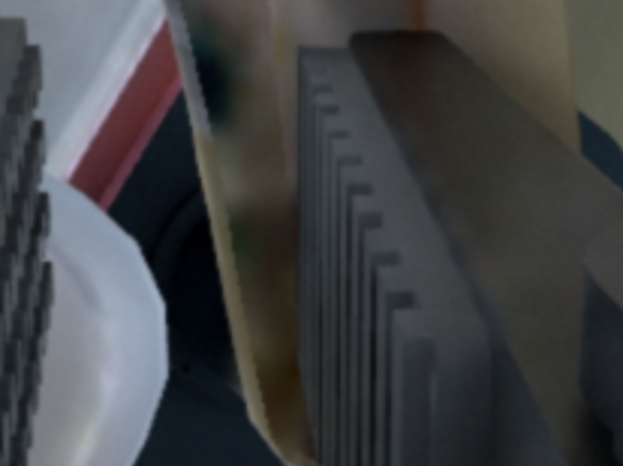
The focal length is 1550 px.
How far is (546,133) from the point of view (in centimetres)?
7.5

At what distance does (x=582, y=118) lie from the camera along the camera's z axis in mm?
1292

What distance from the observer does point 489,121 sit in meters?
0.076

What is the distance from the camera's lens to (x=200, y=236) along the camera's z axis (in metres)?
1.142

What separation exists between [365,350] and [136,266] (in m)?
0.156

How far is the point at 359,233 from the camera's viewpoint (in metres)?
0.067

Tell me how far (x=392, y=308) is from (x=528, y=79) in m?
0.036

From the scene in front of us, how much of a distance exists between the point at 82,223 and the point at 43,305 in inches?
4.50

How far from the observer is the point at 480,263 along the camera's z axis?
59 mm

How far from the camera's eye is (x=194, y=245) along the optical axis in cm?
114.2

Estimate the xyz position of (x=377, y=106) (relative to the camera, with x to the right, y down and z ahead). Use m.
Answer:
(0.003, -0.007, 0.082)

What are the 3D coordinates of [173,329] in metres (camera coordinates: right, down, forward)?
(-0.104, 0.072, 1.169)

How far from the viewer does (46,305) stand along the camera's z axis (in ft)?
0.335

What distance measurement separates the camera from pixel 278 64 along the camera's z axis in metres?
0.095

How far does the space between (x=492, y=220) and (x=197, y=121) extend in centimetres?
3.9

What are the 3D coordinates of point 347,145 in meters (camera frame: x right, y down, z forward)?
(0.002, -0.004, 0.076)
